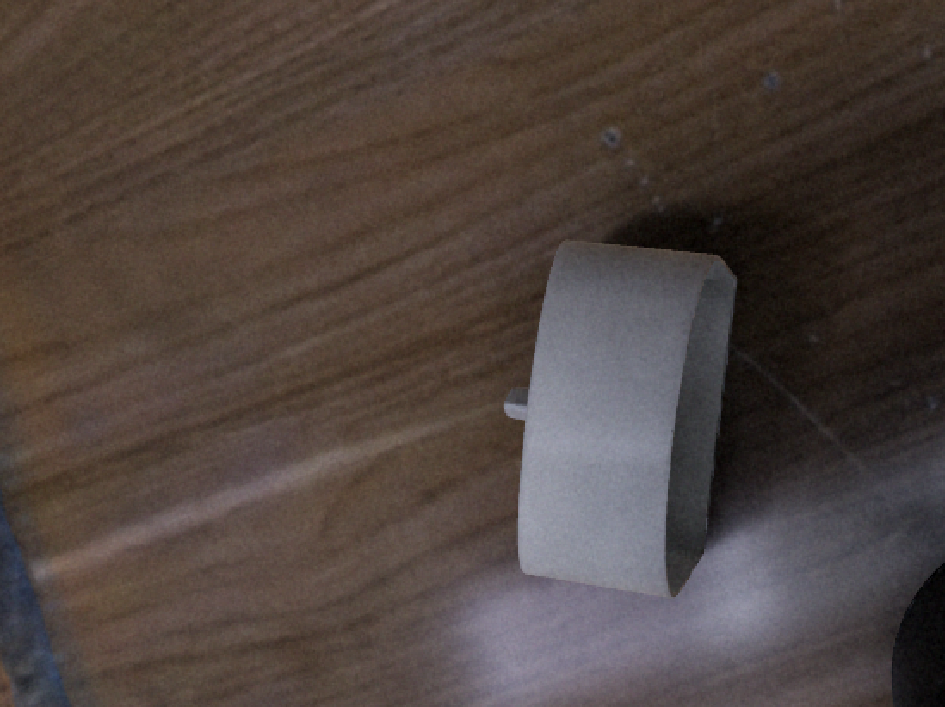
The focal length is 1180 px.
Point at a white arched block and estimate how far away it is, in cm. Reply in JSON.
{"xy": [642, 324], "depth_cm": 24.3}
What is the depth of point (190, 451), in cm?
35.7
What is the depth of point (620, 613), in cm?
32.7
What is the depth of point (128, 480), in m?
0.36
